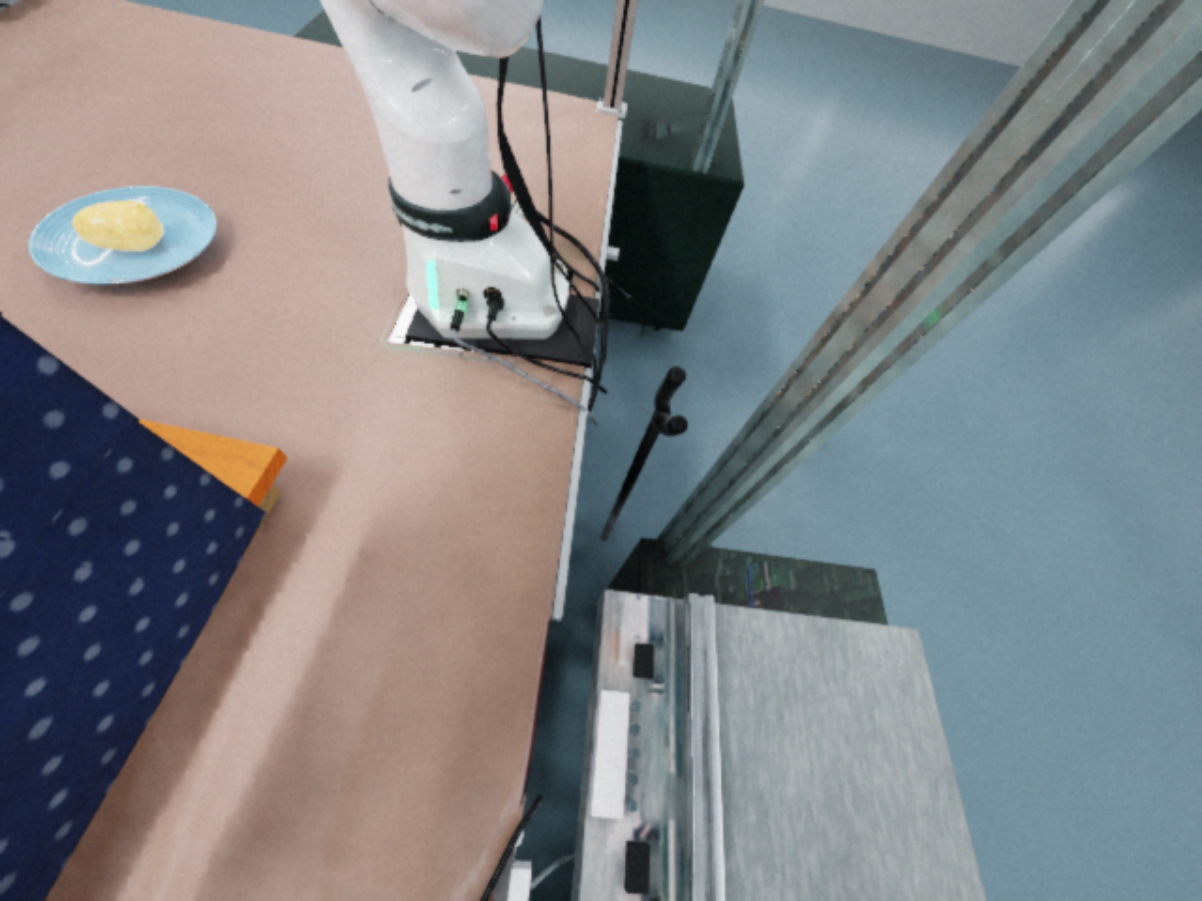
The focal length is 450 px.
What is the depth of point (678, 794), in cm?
46.2
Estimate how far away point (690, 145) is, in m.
1.263
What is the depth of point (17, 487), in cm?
20.2
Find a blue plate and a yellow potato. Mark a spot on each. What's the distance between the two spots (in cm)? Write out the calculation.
Blue plate: at (61, 254), depth ≈ 57.6 cm
Yellow potato: at (136, 220), depth ≈ 57.6 cm
Gap across the image ≈ 10.6 cm
Depth gap = 57.6 - 57.6 = 0.0 cm
Straight-line distance = sqrt(gap across the image^2 + depth gap^2) = sqrt(10.6^2 + 0.0^2) = 10.6 cm
